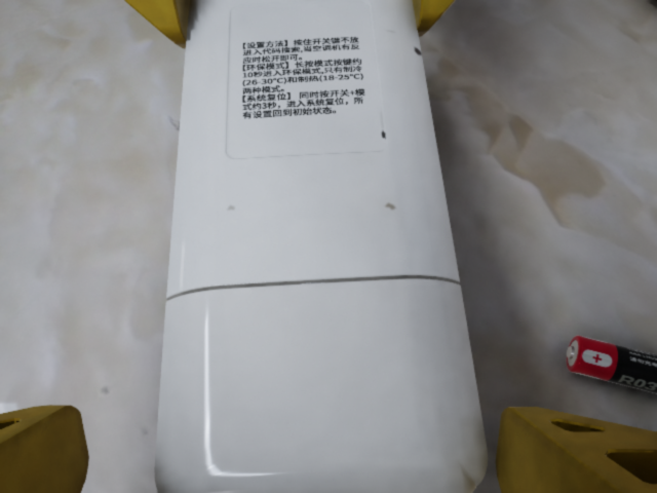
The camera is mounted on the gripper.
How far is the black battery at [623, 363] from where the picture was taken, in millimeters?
About 138 millimeters.
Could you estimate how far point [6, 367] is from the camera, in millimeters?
About 148 millimeters.
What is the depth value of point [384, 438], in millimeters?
About 82 millimeters.
